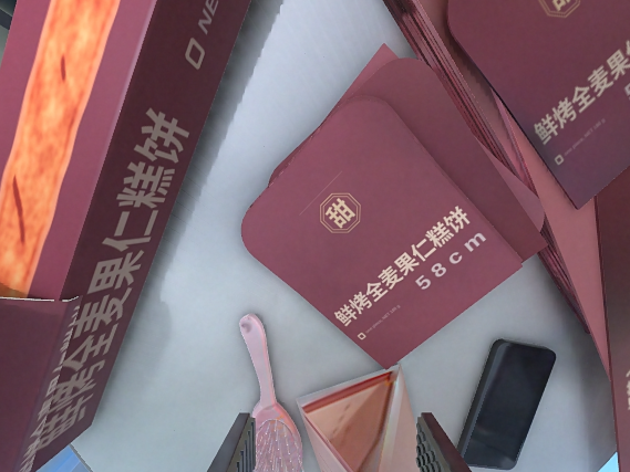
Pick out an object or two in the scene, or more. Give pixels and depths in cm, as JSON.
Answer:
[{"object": "flat maroon sleeves", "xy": [396, 274], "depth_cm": 19.5}, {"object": "pink hairbrush", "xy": [274, 434], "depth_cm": 21.8}, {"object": "flat maroon card", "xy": [403, 80], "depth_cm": 16.0}, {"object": "black phone", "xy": [507, 380], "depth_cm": 23.2}, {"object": "long maroon packaging", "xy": [570, 231], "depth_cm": 18.4}]

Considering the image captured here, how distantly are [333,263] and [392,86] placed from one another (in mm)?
143

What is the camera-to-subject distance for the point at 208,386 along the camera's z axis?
22.4 centimetres

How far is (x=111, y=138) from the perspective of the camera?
0.395 feet

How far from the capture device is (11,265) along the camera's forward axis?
13.1cm

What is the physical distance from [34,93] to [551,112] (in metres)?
0.325

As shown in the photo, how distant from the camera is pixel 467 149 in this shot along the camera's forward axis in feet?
0.555

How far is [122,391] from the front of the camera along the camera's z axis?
0.720 ft

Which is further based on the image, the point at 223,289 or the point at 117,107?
the point at 223,289

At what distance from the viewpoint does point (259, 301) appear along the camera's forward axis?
0.214 metres

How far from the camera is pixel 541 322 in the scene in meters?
0.235

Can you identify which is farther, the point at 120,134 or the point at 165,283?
the point at 165,283

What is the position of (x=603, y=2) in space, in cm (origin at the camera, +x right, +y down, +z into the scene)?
(21.3, -17.2, 15.5)

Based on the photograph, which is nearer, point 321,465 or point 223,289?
point 223,289

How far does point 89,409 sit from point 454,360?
339 mm

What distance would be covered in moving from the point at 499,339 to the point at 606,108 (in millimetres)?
220

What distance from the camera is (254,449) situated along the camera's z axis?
0.102 m

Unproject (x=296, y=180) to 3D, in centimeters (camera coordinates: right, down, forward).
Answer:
(-1.4, -4.5, 17.9)
